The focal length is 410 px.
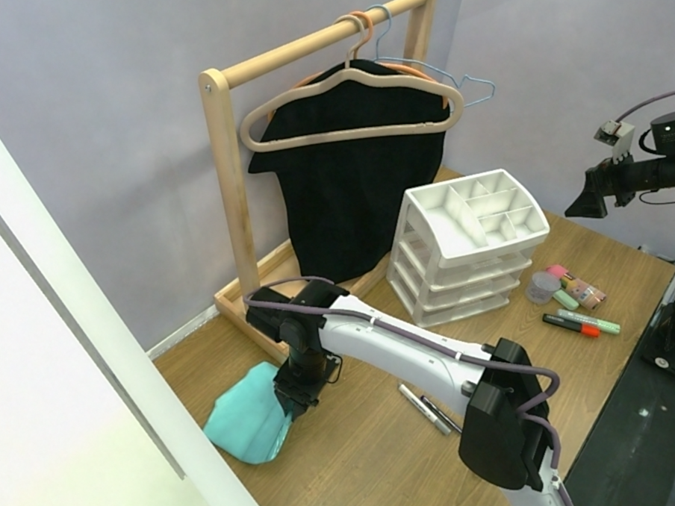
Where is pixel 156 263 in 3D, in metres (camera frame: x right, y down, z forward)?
(-0.359, 0.022, 0.760)

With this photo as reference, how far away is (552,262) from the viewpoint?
112.1 centimetres

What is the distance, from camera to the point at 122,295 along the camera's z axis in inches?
28.76

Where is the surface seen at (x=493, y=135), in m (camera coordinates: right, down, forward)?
(0.456, -0.350, 1.307)

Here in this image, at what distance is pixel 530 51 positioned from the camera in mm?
1133

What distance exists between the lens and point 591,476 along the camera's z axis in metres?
0.747

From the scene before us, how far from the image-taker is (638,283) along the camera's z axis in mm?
1086

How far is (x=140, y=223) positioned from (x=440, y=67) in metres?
0.997

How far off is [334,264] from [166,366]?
0.440 m

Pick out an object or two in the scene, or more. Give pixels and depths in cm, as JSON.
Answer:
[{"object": "white drawer organizer", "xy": [452, 227], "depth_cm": 88.4}, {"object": "beige hanger", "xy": [344, 73], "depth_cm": 71.8}, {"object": "wooden clothes rack", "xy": [230, 182], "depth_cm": 60.8}]

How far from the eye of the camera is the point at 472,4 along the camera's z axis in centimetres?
115.7

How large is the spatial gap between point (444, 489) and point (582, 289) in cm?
56.7

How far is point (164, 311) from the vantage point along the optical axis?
0.844 meters

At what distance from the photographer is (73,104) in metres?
0.511

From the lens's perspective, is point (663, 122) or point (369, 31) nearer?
point (369, 31)

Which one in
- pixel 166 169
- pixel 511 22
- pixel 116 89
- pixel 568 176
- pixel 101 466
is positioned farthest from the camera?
pixel 101 466

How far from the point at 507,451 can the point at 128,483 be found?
4.643ft

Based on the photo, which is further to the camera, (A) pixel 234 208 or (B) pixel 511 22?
(B) pixel 511 22
